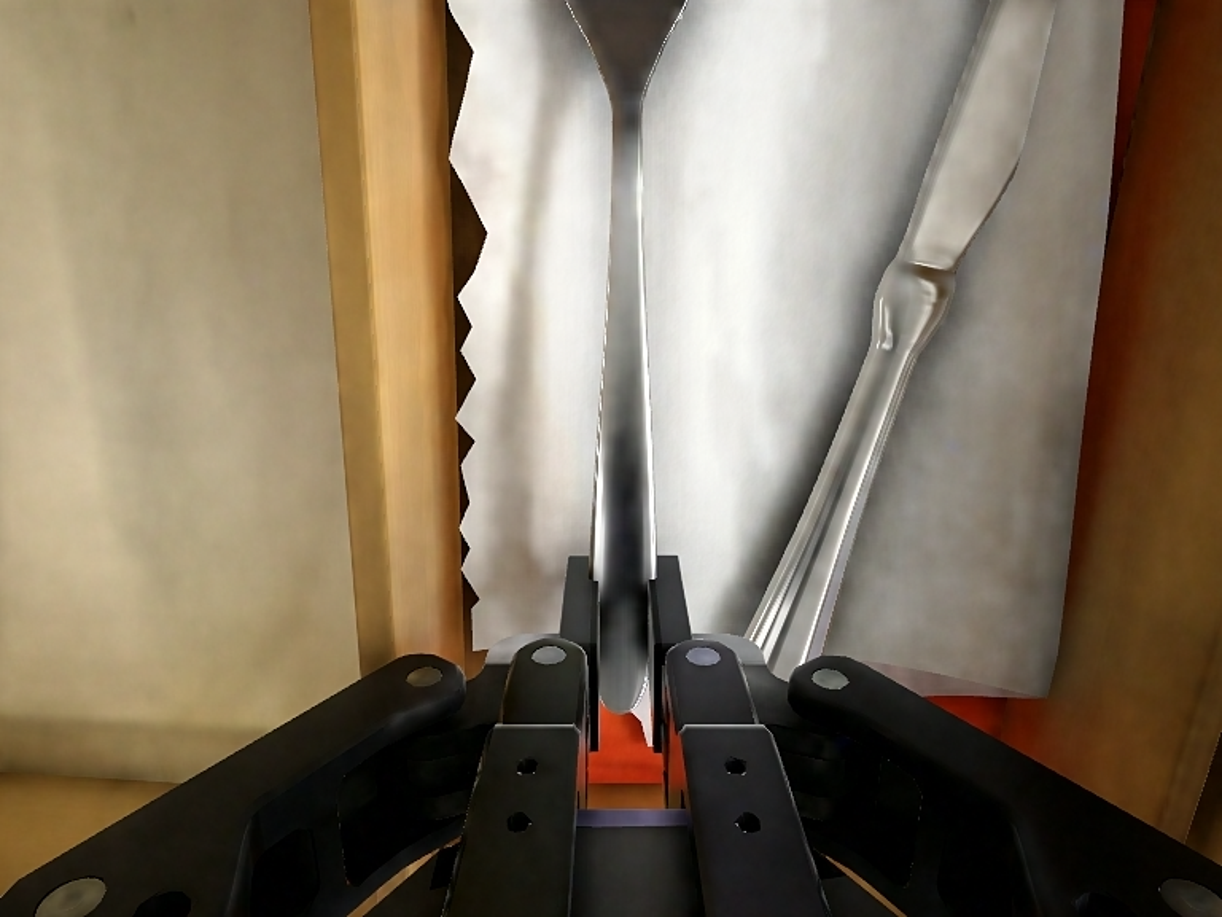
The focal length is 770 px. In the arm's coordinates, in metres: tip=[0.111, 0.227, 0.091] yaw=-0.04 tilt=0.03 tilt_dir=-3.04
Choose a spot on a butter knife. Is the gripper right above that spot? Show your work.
Butter knife: at (998, 48)
Going straight down, the gripper lands at: (622, 567)
Error right in the image ≈ 0.069 m
Error up in the image ≈ 0.109 m
Image right, in the arm's axes = (cos(yaw), sin(yaw)) = (cos(-0.04), sin(-0.04)) = (0.999, -0.040)
Image up, in the arm's axes = (-sin(yaw), cos(yaw)) = (0.040, 0.999)
Move = error right * image right + error up * image up = 0.069 * (0.999, -0.040) + 0.109 * (0.040, 0.999) = (0.073, 0.106) m
New position = tip + move = (0.111, 0.227) + (0.073, 0.106) = (0.184, 0.333) m
Length of the move = sqrt(0.073^2 + 0.106^2) = 0.129 m
Lined up (within 0.02 m)? 0.129 >= 0.02, so no
